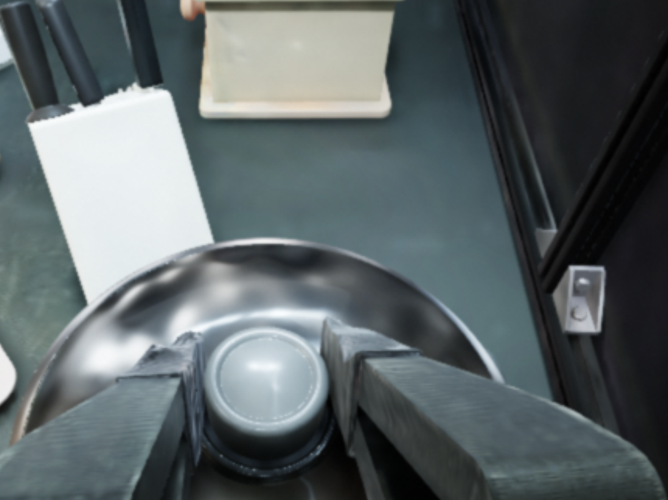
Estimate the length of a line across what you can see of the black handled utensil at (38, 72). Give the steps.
Actual size ≈ 5.4 cm
Edges: (22, 1), (50, 119)
Size in pixels = √((50 − 22)² + (119 − 1)²) = 121 px
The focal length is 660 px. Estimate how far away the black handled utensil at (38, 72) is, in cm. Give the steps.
Distance = focal length × actual size / size in pixels = 660 × 5.4 / 121 = 29.5 cm
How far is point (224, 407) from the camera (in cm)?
13.3
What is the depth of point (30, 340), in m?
0.401
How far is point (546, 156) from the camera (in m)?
0.469
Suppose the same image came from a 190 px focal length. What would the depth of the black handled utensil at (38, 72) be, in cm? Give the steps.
Distance = focal length × actual size / size in pixels = 190 × 5.4 / 121 = 8.5 cm
